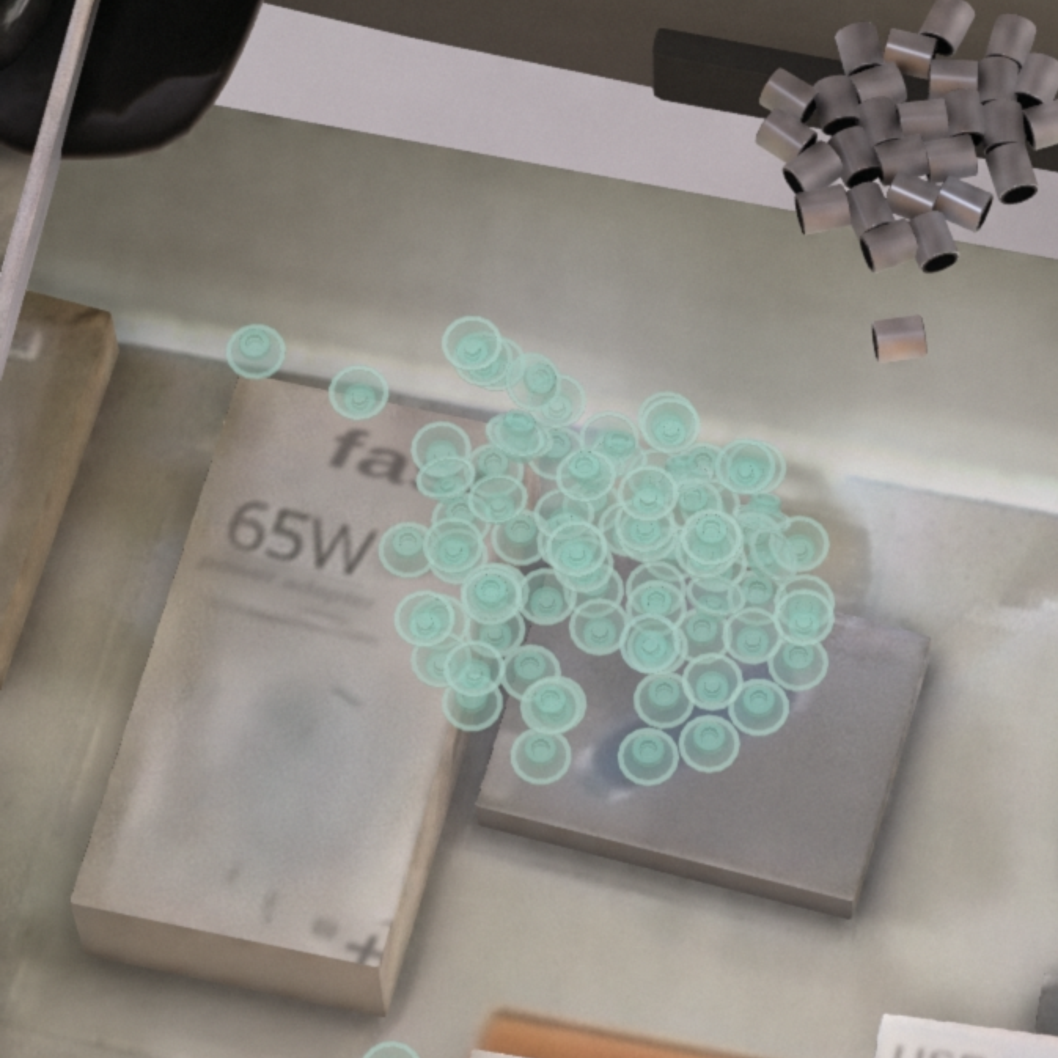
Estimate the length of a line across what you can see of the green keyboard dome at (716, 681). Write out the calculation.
True size ≈ 1.4 cm
Endpoints: (682, 681), (743, 681)
Size in the image = 743 - 682 = 61 px
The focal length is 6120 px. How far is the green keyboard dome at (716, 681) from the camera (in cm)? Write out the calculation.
Distance = focal length * true size / size in the image = 6120 * 1.4 / 61 = 140.5 cm
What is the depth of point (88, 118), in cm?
143.5
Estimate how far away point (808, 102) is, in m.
1.442
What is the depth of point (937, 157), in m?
1.437
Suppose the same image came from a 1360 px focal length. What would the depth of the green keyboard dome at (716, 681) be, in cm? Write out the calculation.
Distance = focal length * true size / size in the image = 1360 * 1.4 / 61 = 31.2 cm
